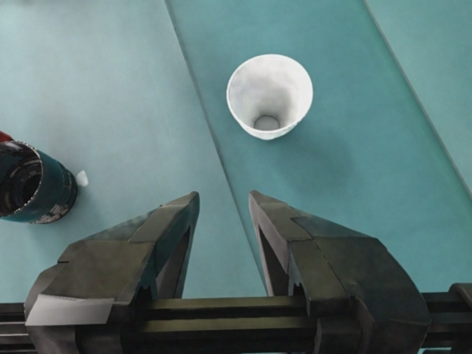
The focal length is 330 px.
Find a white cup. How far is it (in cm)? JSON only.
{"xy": [273, 101], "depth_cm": 35.7}
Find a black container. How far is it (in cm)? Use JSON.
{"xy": [26, 159], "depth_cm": 34.6}
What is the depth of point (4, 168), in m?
0.337
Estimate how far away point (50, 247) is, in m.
0.347
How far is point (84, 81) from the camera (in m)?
0.402
